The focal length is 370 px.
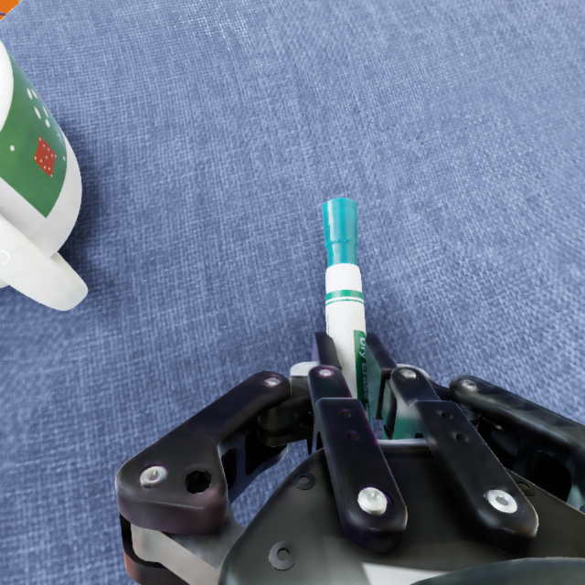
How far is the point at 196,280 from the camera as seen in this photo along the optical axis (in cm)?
21.5

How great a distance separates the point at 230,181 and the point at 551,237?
0.685ft

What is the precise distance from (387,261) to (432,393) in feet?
0.393

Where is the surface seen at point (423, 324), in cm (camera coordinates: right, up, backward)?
(7.6, -1.9, -21.4)

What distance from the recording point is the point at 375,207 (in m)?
0.237

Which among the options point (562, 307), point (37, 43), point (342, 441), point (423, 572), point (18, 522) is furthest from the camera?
point (37, 43)

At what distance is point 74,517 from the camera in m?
0.175

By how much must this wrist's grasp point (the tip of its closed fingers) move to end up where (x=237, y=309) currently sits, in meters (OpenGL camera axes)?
(-0.055, 0.019, -0.038)

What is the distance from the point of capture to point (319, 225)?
9.09 inches

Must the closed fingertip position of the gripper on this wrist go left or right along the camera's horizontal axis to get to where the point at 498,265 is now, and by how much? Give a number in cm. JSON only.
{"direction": "right", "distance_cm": 10.4}

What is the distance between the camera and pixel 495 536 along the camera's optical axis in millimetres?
68

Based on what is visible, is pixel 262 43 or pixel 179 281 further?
pixel 262 43

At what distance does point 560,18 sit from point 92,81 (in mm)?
369

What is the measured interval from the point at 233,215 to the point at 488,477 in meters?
0.191

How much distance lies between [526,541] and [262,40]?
32.0 cm

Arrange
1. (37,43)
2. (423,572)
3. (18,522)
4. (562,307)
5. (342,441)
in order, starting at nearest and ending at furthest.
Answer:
(423,572) → (342,441) → (18,522) → (562,307) → (37,43)

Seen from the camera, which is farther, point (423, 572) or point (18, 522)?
point (18, 522)

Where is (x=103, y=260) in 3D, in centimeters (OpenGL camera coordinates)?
(-11.0, 1.8, -21.5)

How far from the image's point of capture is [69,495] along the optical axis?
6.98 inches

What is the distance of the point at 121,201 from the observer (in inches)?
8.98

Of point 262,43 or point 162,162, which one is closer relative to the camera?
point 162,162

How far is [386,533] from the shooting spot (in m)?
0.065

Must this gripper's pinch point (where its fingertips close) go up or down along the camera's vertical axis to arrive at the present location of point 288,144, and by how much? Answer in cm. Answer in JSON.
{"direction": "up", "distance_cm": 12.7}

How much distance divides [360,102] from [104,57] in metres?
0.185

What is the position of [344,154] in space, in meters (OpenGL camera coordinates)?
(0.035, 0.092, -0.249)

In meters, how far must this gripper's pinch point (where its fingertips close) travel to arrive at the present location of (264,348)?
0.050

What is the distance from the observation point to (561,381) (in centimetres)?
20.9
